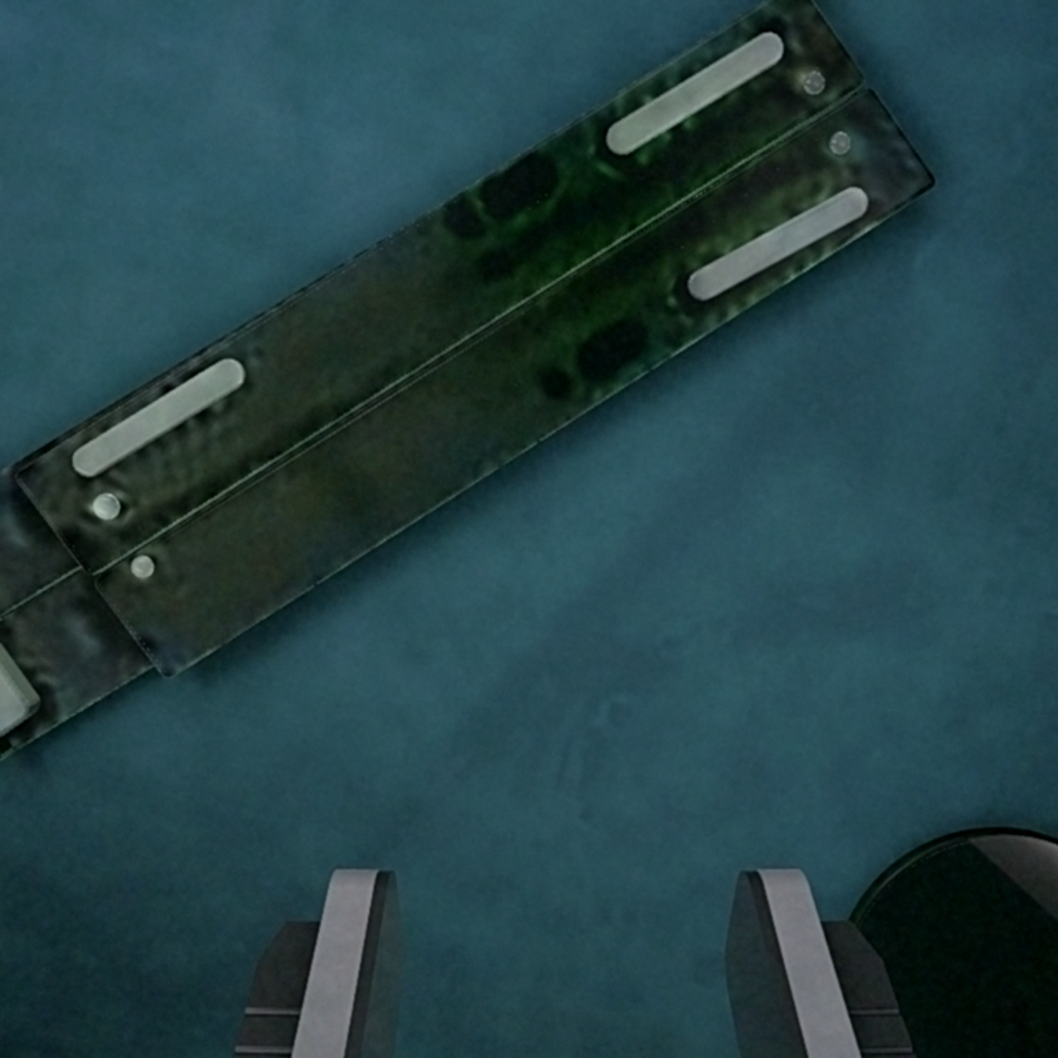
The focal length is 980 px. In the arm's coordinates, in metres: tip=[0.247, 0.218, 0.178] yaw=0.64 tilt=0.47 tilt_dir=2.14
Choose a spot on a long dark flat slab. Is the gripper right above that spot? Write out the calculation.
Long dark flat slab: at (460, 385)
Going straight down, the gripper lands at: (527, 659)
Offset right in the picture ≈ -0.016 m
Offset up in the picture ≈ 0.071 m
Picture right, in the arm's axes = (cos(yaw), sin(yaw)) = (cos(0.64), sin(0.64)) = (0.802, 0.597)
Picture up, in the arm's axes = (-sin(yaw), cos(yaw)) = (-0.597, 0.802)
Move = offset right · picture right + offset up · picture up = -0.016 · (0.802, 0.597) + 0.071 · (-0.597, 0.802) = (-0.055, 0.047) m
Target = tip + move = (0.247, 0.218) + (-0.055, 0.047) = (0.192, 0.265) m
Distance to move = √((-0.055)² + 0.047²) = 0.072 m
Lined up (within 0.02 m)? 0.072 ≥ 0.02, so no
